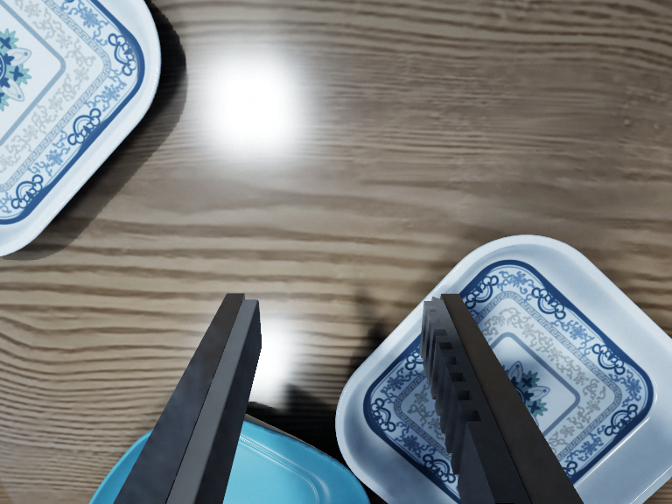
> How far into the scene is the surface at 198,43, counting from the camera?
9 inches
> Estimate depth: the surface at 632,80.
9 inches
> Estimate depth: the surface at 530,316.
9 inches
